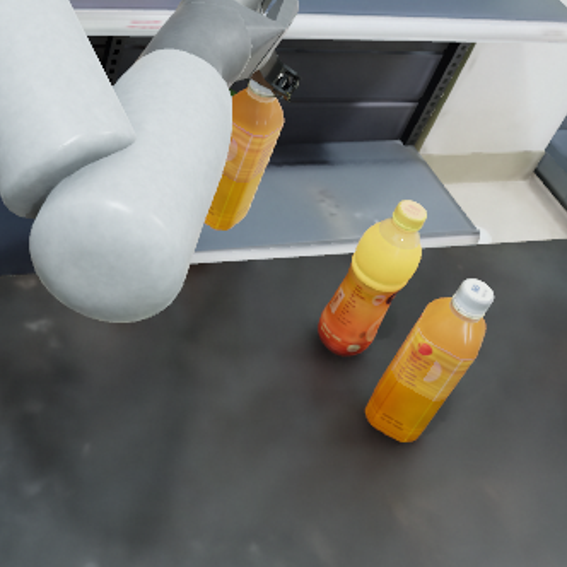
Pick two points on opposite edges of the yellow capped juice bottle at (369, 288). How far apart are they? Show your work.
Real size ≈ 5.3 cm
Opposite edges: (346, 276), (390, 300)
Apparent size = √((390 - 346)² + (300 - 276)²) = 50 px
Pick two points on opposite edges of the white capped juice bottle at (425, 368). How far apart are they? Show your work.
Real size ≈ 6.3 cm
Opposite edges: (398, 351), (453, 386)
Apparent size = √((453 - 398)² + (386 - 351)²) = 65 px
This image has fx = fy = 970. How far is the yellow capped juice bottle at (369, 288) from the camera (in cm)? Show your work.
Depth = focal length · real size / apparent size = 970 · 5.3 / 50 = 102.8 cm
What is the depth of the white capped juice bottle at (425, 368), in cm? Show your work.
Depth = focal length · real size / apparent size = 970 · 6.3 / 65 = 94.0 cm
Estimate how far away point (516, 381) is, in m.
1.142
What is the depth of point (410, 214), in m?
0.980
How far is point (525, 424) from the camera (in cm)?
109.6
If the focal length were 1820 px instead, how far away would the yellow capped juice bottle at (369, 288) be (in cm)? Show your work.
Depth = focal length · real size / apparent size = 1820 · 5.3 / 50 = 192.9 cm
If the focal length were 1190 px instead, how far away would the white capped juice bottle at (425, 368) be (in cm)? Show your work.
Depth = focal length · real size / apparent size = 1190 · 6.3 / 65 = 115.3 cm
